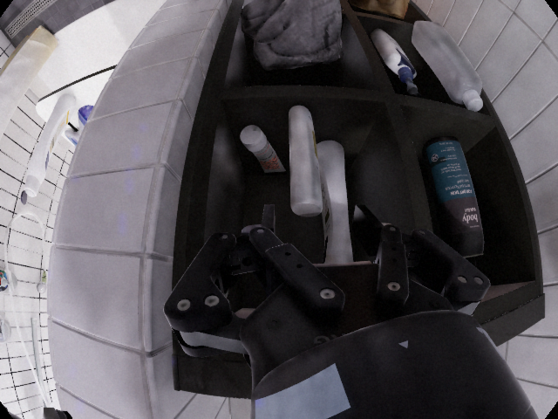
Euclidean distance, fingertips → the body wash bottle at (445,161)?
Approximately 233 millimetres
On which side, left or right, of the fingers is the small white tube at (270,163)?
Left
How far is the small white tube at (270,163) beyond where the jaws currently end, along the gripper axis?
Approximately 178 millimetres
From the wrist camera view, is the point at (353,162) on the gripper's left side?
No
Are my fingertips within 190 millimetres of the point at (432,58)?
No
To center the gripper on the point at (206,5), go left or right?
Left
How far away is the white container at (307,179) from the hand's fingertips?
Approximately 51 millimetres
